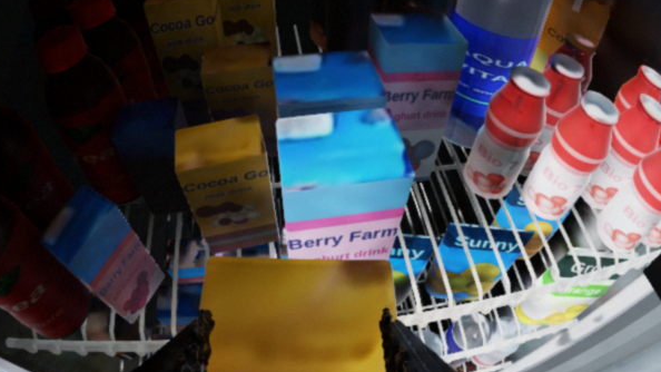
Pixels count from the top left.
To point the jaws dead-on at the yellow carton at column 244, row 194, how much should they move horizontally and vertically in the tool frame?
Left by 1.2 in / down by 0.7 in.

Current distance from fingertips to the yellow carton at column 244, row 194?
About 4.8 in.

